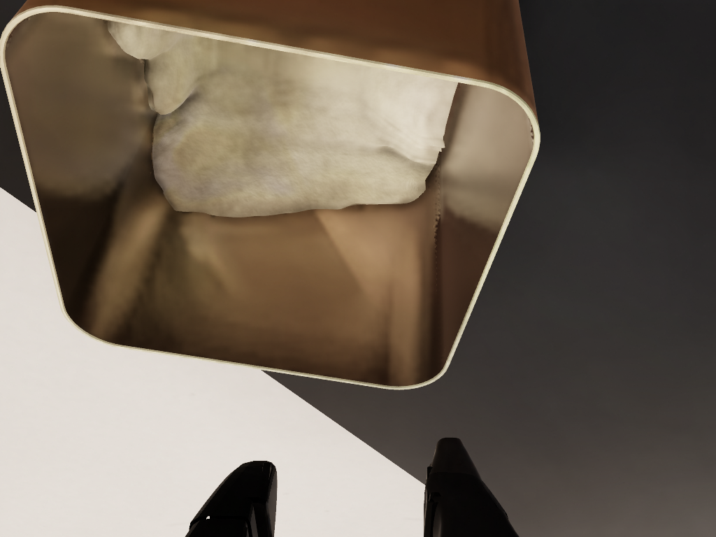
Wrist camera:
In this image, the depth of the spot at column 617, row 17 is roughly 17 cm.
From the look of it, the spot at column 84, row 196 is 14 cm from the camera.
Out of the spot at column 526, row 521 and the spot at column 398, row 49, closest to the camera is the spot at column 398, row 49.
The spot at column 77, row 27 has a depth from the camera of 12 cm.
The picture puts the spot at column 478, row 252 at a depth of 13 cm.
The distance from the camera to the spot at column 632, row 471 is 33 cm.
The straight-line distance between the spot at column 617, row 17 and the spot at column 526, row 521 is 27 cm.
